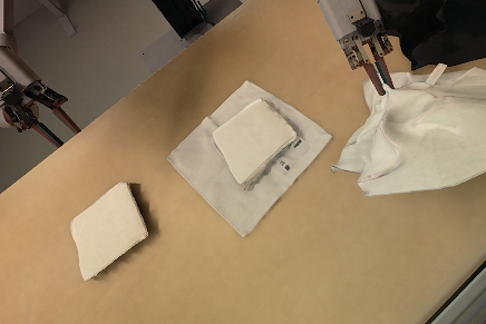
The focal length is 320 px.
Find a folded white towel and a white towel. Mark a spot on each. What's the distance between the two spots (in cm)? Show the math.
Folded white towel: pixel (113, 234), depth ≈ 71.5 cm
White towel: pixel (212, 185), depth ≈ 74.2 cm
Gap across the image ≈ 24.1 cm
Depth gap = 74.2 - 71.5 = 2.7 cm
Distance = sqrt(gap across the image^2 + depth gap^2) = sqrt(24.1^2 + 2.7^2) = 24.3 cm
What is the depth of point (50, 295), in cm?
72.4
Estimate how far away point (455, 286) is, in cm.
53.9
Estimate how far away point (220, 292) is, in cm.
63.3
